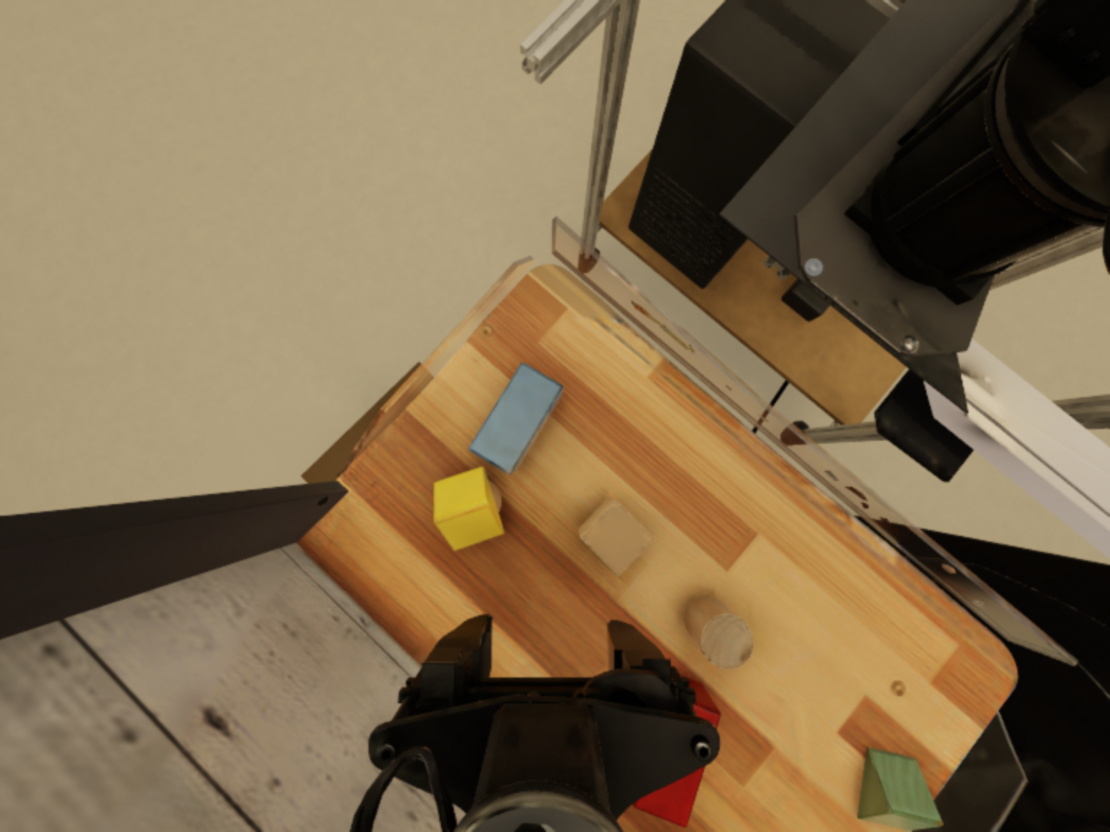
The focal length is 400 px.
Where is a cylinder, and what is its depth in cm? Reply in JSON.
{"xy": [732, 646], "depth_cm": 21.8}
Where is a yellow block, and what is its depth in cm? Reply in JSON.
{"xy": [454, 506], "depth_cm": 21.0}
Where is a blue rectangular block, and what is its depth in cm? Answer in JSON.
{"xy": [523, 405], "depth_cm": 23.3}
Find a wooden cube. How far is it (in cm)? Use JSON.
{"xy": [622, 527], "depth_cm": 22.6}
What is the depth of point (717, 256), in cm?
55.7
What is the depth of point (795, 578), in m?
0.251
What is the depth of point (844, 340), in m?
0.642
